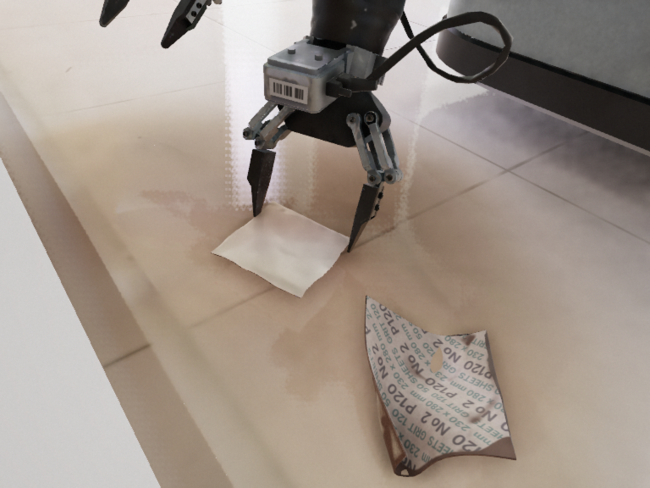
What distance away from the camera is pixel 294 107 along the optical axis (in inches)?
11.43

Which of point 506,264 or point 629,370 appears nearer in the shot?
point 629,370

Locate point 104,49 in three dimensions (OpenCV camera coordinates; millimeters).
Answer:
(-370, -326, 752)

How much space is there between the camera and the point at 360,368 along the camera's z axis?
301mm

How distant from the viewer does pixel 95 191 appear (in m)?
0.44

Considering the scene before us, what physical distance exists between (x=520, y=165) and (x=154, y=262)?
0.42m

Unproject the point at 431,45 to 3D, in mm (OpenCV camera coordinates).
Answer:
(212, -396, 895)

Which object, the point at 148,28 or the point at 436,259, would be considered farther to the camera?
the point at 148,28

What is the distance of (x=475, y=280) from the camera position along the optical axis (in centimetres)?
37.5

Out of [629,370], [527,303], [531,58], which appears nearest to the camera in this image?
[629,370]

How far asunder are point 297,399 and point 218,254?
13.3 centimetres

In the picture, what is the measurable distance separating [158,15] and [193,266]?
0.79m

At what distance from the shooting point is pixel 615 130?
0.47 metres

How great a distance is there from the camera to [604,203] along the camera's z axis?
0.48 meters

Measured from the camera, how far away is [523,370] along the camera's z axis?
0.31 metres

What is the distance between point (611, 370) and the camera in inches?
12.33

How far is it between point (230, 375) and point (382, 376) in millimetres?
98
